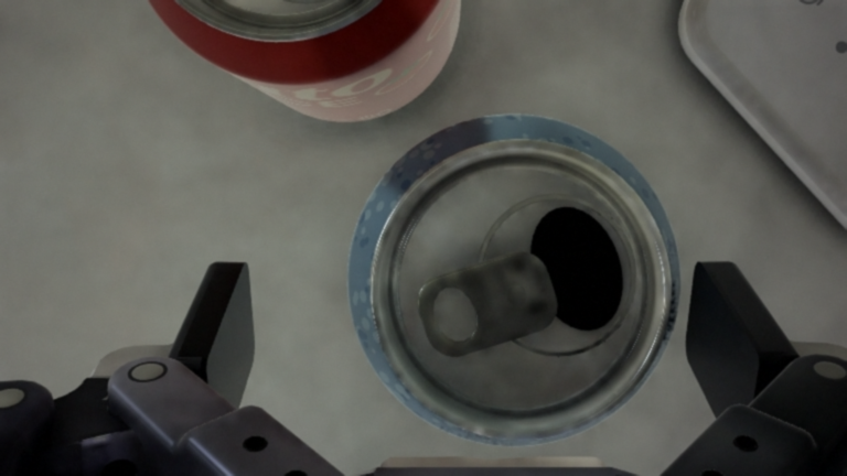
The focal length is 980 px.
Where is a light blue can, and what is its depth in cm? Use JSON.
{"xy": [563, 302], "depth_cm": 17.8}
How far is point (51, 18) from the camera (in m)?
0.295
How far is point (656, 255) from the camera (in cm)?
17.4
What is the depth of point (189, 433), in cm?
12.6
